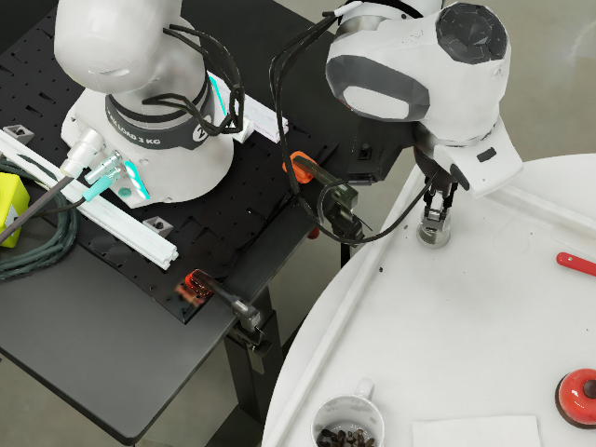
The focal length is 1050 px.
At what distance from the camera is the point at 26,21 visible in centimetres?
146.0

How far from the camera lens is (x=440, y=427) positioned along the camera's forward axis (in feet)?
4.051

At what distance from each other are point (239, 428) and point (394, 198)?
23.68 inches

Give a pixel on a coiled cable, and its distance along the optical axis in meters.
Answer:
[74, 232], 1.287 meters

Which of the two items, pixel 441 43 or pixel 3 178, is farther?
pixel 3 178

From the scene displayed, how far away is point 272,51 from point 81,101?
28.8cm

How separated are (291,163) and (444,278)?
24.7cm

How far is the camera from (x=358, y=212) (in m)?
2.204

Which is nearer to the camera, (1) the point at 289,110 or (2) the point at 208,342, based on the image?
(2) the point at 208,342

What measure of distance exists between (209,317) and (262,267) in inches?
3.53

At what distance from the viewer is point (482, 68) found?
3.238ft

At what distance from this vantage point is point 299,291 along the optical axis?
2.123m

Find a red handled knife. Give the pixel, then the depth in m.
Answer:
(588,269), 1.317 m

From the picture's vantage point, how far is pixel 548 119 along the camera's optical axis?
90.47 inches

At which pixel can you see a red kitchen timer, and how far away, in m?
[584, 387], 1.211 m

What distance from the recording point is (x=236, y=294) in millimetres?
1262

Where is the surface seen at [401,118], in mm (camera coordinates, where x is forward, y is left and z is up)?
(1058, -104, 105)

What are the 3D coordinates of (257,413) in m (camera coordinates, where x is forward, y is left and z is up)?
(1.869, 0.072, -0.336)

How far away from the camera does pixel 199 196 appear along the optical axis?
4.219ft

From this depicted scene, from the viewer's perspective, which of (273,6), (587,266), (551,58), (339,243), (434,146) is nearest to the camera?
(434,146)
